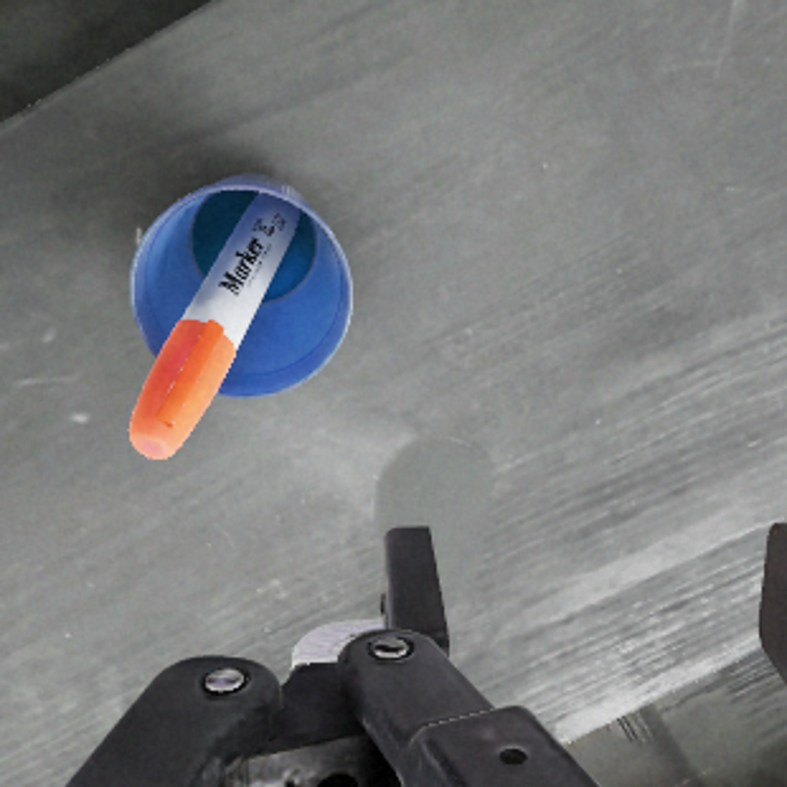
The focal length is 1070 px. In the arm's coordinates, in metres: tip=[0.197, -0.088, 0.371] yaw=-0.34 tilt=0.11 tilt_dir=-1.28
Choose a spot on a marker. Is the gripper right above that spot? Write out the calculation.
Marker: at (247, 244)
Where the gripper would land: (423, 210)
Gap right in the picture: about -0.070 m
Gap up in the picture: about -0.003 m
Picture right, in the arm's axes = (cos(yaw), sin(yaw)) = (cos(-0.34), sin(-0.34)) = (0.943, -0.333)
Picture up, in the arm's axes = (-sin(yaw), cos(yaw)) = (0.333, 0.943)
Move = gap right * picture right + gap up * picture up = -0.070 * (0.943, -0.333) + (-0.003) * (0.333, 0.943) = (-0.067, 0.020) m
New position = tip + move = (0.197, -0.088) + (-0.067, 0.020) = (0.130, -0.068) m
Distance to move = sqrt((-0.067)^2 + 0.020^2) = 0.070 m
Lined up (within 0.02 m)? 0.070 >= 0.02, so no
